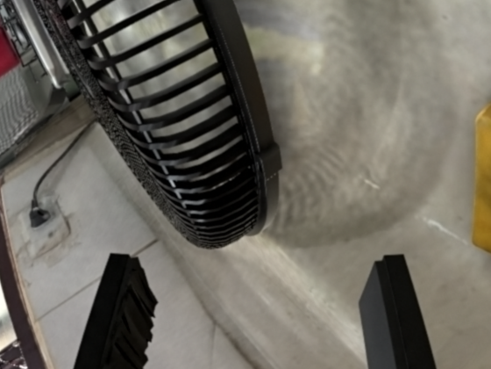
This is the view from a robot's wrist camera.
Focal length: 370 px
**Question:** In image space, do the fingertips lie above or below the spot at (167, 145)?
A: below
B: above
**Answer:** A

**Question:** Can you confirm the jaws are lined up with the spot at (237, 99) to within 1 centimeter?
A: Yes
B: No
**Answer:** B

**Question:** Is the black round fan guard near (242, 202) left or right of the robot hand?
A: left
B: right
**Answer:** A

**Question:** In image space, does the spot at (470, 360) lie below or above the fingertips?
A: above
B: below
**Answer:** B

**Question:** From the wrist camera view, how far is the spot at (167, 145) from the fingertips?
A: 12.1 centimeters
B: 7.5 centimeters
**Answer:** B

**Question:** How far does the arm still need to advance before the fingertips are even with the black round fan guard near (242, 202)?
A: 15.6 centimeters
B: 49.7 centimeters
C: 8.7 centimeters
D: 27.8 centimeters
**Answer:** C

